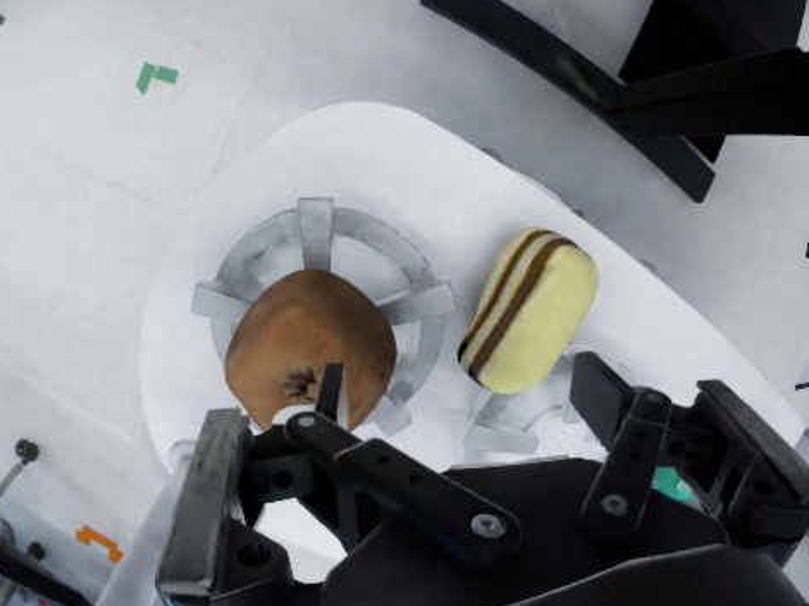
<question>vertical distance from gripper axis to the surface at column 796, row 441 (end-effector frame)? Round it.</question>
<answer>down: 15 cm</answer>
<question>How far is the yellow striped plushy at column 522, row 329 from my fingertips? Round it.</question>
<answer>5 cm</answer>
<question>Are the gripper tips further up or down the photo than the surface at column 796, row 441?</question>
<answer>up</answer>
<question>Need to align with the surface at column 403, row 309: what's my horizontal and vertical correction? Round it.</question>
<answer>left: 2 cm, up: 1 cm</answer>
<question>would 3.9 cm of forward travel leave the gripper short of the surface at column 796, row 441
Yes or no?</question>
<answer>yes</answer>
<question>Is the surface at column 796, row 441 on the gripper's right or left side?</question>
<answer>right</answer>
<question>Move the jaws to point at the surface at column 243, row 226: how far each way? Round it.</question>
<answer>left: 10 cm, up: 4 cm</answer>
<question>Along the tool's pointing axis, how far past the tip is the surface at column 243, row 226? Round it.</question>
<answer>8 cm</answer>
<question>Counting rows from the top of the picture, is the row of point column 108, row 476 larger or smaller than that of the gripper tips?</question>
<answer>larger</answer>
